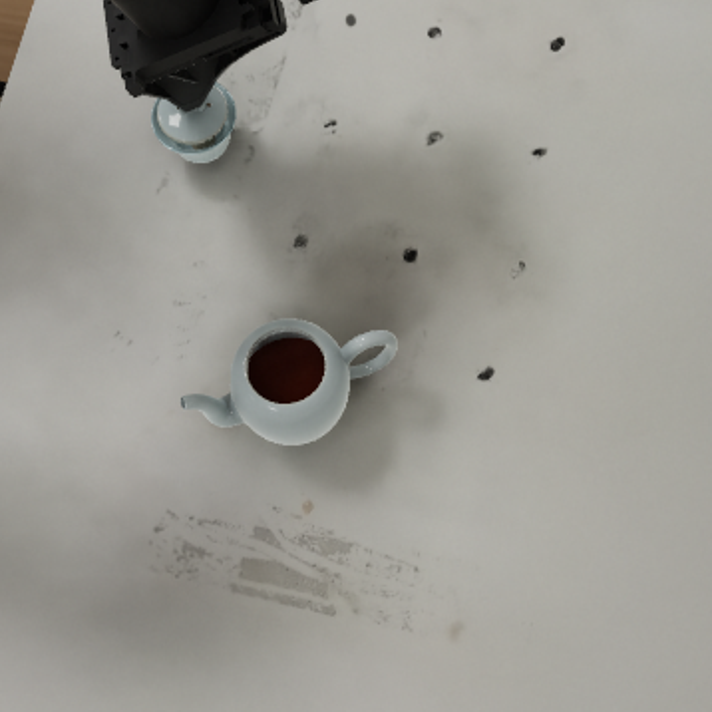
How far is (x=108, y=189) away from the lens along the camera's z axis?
853 millimetres

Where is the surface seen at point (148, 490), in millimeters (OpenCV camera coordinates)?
(-130, 84, 789)

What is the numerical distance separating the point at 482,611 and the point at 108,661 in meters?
0.224

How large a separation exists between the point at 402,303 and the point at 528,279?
8.2 centimetres

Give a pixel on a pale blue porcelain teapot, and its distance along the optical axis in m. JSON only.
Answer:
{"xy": [269, 368], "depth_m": 0.772}

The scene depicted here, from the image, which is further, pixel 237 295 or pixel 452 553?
pixel 237 295

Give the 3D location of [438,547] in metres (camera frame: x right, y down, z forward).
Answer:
(0.049, 0.115, 0.776)

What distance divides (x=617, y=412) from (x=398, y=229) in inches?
7.15

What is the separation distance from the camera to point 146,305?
32.56 inches

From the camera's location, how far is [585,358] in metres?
0.811

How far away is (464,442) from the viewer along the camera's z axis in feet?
2.610

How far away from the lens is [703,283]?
82.5 cm

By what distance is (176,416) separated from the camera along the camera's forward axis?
2.636ft

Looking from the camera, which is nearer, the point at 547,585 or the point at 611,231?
the point at 547,585

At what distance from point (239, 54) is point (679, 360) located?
1.086 feet

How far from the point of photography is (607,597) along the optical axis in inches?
30.15

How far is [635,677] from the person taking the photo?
752 mm

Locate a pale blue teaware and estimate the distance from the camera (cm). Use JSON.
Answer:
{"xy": [209, 122], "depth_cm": 81.1}
